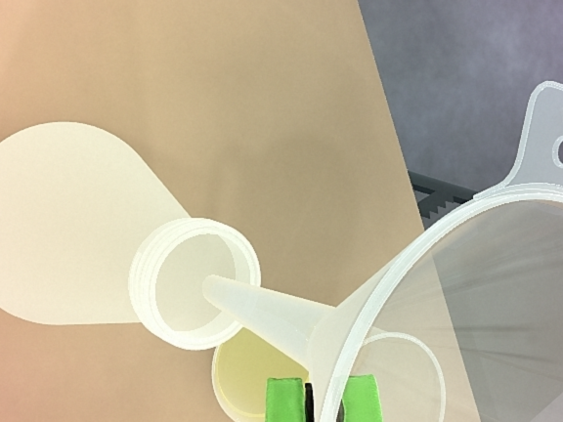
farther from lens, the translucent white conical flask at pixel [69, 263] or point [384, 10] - point [384, 10]
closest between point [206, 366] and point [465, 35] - point [206, 366]
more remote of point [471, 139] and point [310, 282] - point [471, 139]
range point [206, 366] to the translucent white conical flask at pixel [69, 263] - 186 mm
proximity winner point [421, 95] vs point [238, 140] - point [238, 140]
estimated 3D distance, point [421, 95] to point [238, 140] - 1304 mm
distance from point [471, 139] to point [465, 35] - 234 mm
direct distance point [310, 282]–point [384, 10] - 1227 mm
